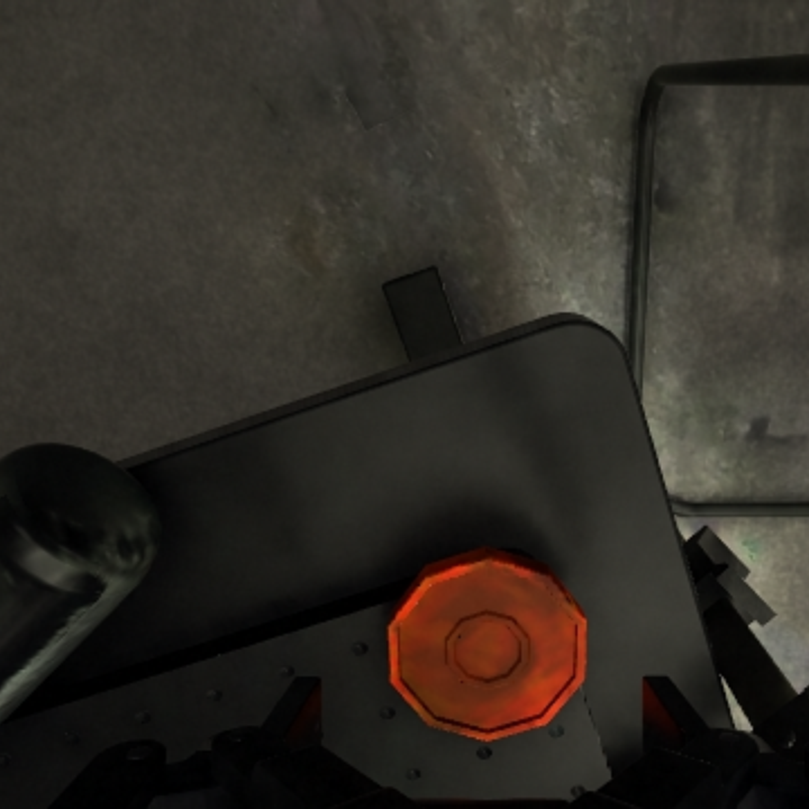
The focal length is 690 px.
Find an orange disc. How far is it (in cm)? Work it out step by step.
Location: (526, 657)
Edges: (389, 643), (586, 643)
Size in pixels = 586 − 389 = 197 px
True size ≈ 6.1 cm
Distance from the camera = focal length × true size ÷ size in pixels = 690 × 6.1 ÷ 197 = 21.4 cm
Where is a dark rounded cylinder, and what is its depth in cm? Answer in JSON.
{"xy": [25, 562], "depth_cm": 17.3}
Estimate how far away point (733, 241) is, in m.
0.932
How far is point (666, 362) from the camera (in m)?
0.970
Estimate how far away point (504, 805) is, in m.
0.120
